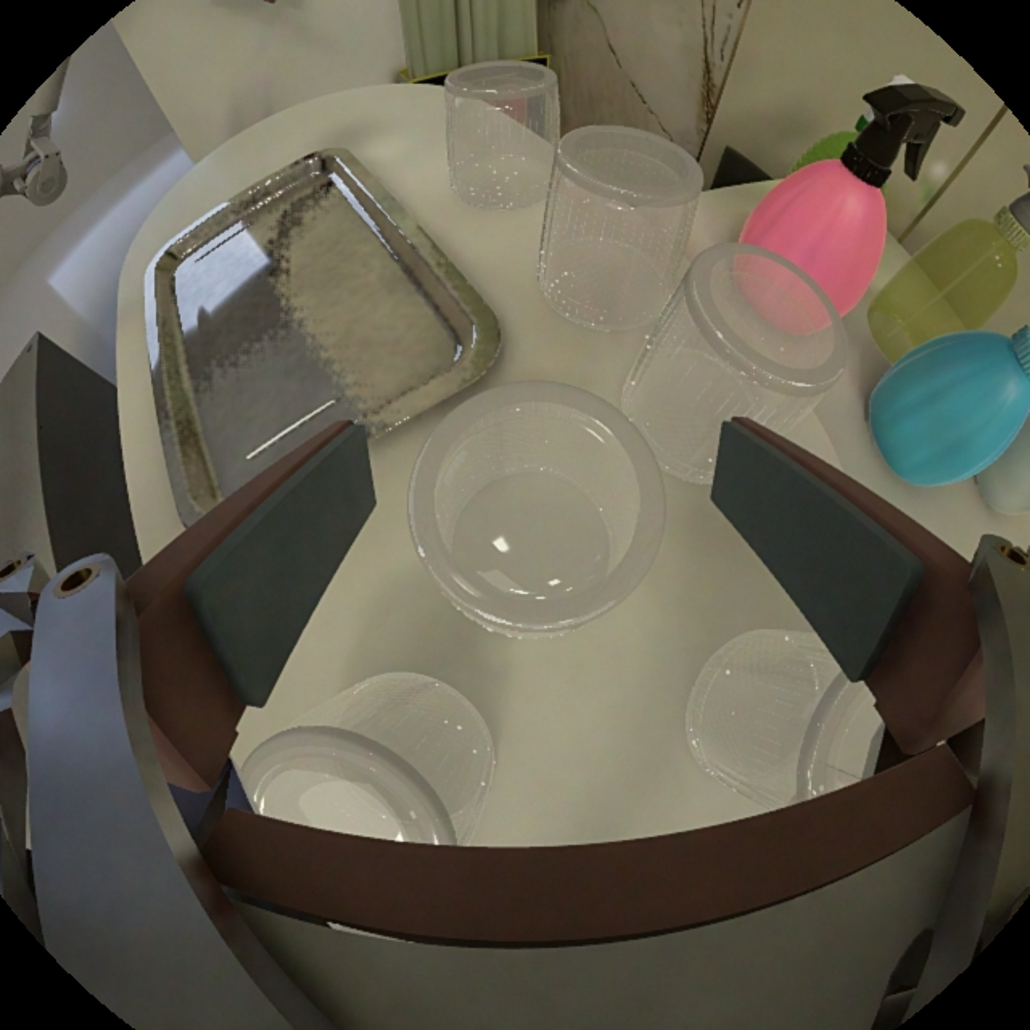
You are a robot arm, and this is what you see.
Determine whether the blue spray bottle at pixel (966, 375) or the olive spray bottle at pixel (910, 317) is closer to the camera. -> The blue spray bottle.
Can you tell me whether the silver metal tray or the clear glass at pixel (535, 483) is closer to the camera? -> The clear glass.
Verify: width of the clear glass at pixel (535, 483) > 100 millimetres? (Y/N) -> N.
